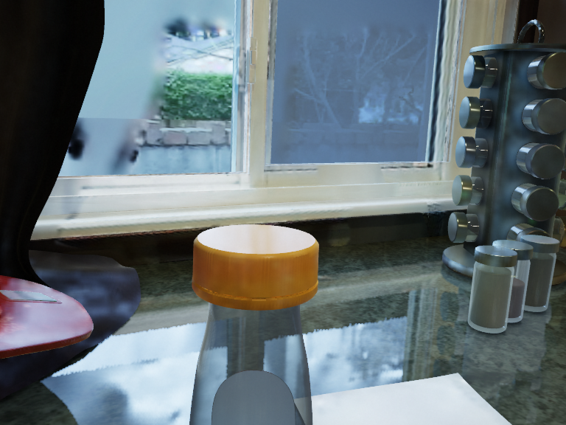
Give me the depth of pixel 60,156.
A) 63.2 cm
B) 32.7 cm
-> A
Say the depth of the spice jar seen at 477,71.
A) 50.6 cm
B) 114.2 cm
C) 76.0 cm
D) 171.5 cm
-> C
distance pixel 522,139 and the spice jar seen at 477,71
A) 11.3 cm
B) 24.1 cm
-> A
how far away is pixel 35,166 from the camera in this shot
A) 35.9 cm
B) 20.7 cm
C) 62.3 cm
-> C
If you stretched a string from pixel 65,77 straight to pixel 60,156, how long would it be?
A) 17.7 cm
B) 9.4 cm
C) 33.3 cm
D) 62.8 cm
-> B
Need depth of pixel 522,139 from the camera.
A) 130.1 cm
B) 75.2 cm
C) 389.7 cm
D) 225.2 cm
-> B
